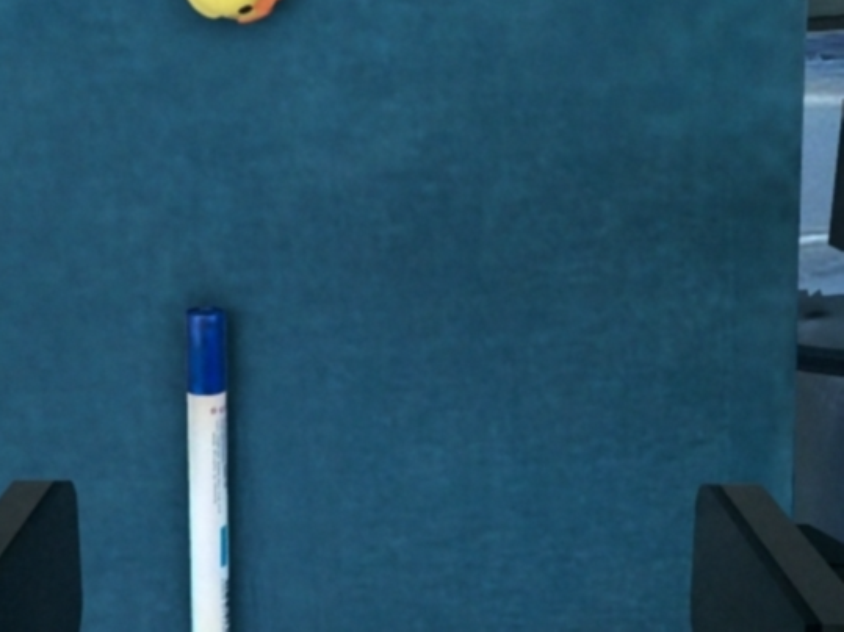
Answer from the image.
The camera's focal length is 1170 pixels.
To center on the spot at pixel x=434, y=553, the arm must translate right.
Aligning the TCP with the spot at pixel x=564, y=626 requires a shift to the right.
According to the wrist camera, the spot at pixel x=564, y=626 sits relative to the claw's center line at 16.2 centimeters down.
Measured from the fingertips, the spot at pixel x=301, y=521 is 30.4 centimeters away.
Looking down the gripper's axis, the fingertips are behind the spot at pixel x=434, y=553 by 27.6 centimeters.
The up/down offset of the spot at pixel x=434, y=553 from the tool axis, in the gripper frame, is 13.4 centimeters down.
